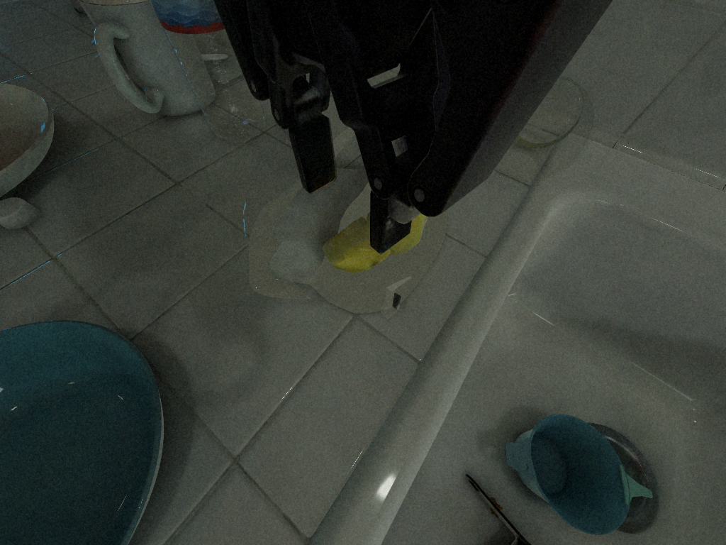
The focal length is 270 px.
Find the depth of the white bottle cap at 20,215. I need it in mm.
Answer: 225
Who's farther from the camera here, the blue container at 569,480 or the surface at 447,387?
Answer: blue container at 569,480
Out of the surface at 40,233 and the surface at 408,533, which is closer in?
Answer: surface at 40,233
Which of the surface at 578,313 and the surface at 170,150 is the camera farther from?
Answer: surface at 578,313
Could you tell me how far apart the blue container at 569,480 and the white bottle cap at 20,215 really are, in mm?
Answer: 608
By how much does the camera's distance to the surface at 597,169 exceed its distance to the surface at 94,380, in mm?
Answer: 128
